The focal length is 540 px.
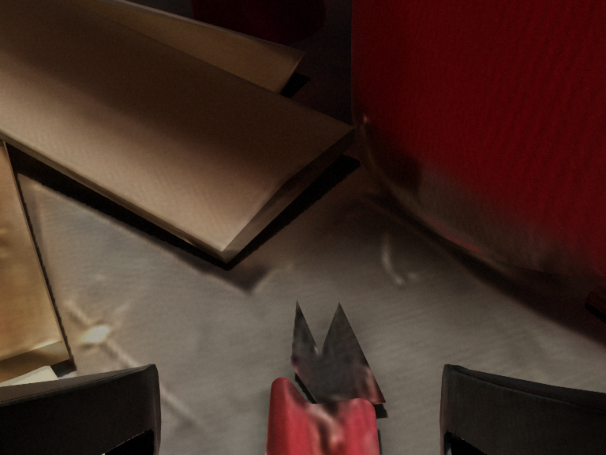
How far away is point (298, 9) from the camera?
0.914 feet

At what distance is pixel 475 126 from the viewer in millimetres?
161

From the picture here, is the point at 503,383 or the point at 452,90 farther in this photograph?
the point at 452,90

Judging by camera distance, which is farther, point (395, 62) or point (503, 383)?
point (395, 62)

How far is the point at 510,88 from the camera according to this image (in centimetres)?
14.7

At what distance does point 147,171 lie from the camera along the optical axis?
0.652 feet

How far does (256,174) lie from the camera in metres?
0.198

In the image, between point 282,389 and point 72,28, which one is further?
point 72,28

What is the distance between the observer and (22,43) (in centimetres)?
23.1

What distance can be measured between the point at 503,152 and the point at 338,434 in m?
0.093

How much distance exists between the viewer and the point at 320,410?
14.5cm

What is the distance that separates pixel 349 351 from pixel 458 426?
0.084 metres

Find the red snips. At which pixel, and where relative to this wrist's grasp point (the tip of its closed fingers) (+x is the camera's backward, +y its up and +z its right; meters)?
(346, 424), offset (-0.050, -0.022, 0.013)

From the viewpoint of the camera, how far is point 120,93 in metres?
0.218

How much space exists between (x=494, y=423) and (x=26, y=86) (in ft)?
0.716

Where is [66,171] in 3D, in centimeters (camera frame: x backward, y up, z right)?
(-20.2, 2.1, -8.8)

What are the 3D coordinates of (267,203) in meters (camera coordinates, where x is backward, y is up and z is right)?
(-0.193, 0.009, -0.013)

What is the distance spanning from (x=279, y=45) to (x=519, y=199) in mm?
149

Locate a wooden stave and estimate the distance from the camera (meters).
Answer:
(192, 124), 0.211 meters
